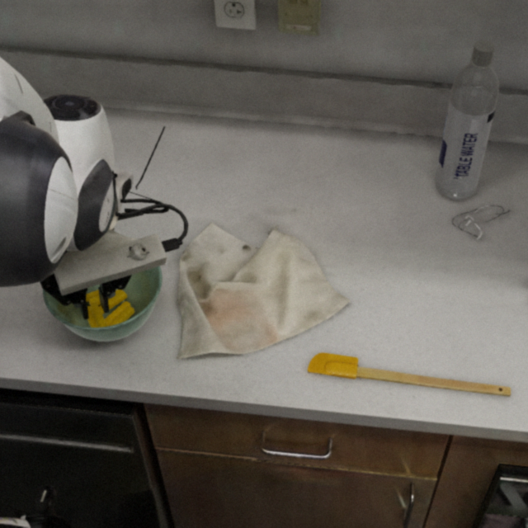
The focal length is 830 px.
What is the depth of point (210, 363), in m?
1.20
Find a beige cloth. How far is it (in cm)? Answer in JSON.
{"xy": [214, 288], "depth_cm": 124.1}
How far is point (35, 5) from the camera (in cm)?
144.7
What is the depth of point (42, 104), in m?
0.66
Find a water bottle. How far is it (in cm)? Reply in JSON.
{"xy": [465, 138], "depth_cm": 131.5}
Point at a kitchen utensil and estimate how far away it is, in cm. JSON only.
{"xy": [330, 364], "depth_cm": 119.1}
